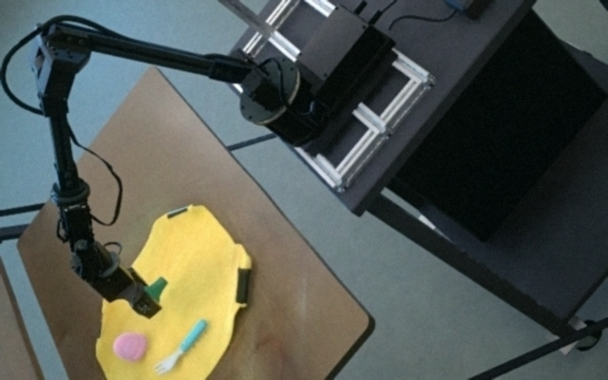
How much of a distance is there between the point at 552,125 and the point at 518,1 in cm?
55.1

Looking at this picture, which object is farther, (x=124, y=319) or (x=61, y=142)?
(x=124, y=319)

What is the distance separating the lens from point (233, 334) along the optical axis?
3.970ft

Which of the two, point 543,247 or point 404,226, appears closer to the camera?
point 404,226

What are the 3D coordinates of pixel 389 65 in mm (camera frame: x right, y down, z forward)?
(114, -167, 1194)

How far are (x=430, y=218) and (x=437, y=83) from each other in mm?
702

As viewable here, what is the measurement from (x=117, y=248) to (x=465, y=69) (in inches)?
26.35

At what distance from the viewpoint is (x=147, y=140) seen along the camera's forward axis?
5.112ft

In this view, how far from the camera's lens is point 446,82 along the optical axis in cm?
114.4

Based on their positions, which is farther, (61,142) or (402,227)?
(402,227)

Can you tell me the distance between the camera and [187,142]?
147.5 cm

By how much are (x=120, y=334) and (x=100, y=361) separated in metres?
0.05

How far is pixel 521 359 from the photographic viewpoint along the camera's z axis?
1294 mm

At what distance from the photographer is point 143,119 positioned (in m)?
1.60

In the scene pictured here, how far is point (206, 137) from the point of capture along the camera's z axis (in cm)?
144.5

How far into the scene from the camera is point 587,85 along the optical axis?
161.7 centimetres

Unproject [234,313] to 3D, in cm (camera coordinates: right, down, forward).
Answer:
(-9.4, 16.7, 120.4)
